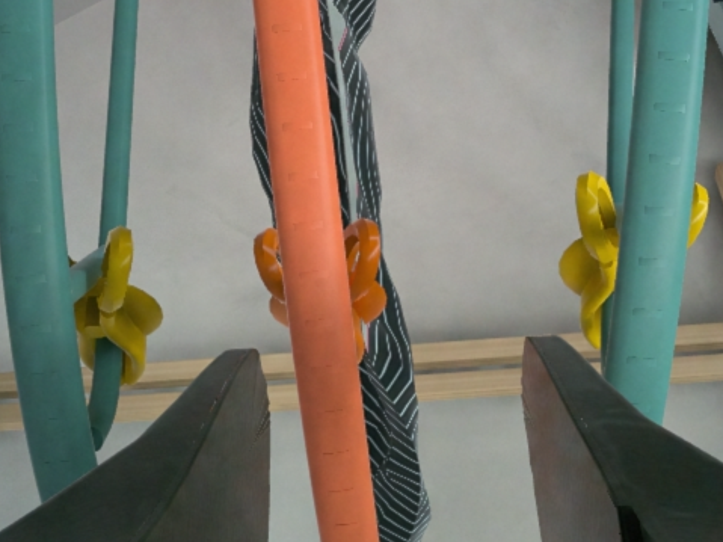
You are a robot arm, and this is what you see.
how much farther is point (417, 529) compared to point (529, 406)
[A] 9.2 cm [B] 4.6 cm [C] 18.2 cm [D] 36.3 cm
C

What's the z-distance of the teal hanger @ (17, 94) from the camera?
[A] 8.9 cm [B] 17.5 cm
B

I want to know how far point (411, 467) is from the camera.
[A] 29.3 cm [B] 6.9 cm [C] 3.4 cm [D] 14.2 cm
A

please estimate depth for point (136, 151)
[A] 19.3 cm [B] 9.9 cm [C] 37.8 cm [D] 74.1 cm
D

Let me know the depth of point (397, 331).
[A] 42.7 cm [B] 69.6 cm [C] 26.2 cm
C

Report the depth value at point (272, 530).
[A] 30.4 cm [B] 126.5 cm [C] 62.0 cm [D] 14.9 cm
C

Tell me how far into the scene point (322, 447) sits, measured from the camera.
[A] 18.7 cm [B] 34.0 cm
A

